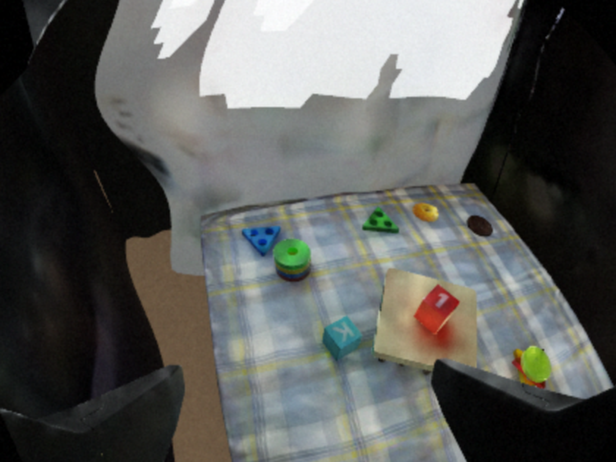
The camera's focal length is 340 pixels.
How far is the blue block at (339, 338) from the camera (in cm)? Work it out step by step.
True size ≈ 4.0 cm
Opposite edges: (325, 347), (357, 328)
Apparent size = √((357 - 325)² + (347 - 328)²) = 37 px
Depth = focal length · true size / apparent size = 340 · 4.0 / 37 = 36.8 cm
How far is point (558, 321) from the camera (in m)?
0.367
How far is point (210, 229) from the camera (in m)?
0.472
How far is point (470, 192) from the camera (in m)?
0.534
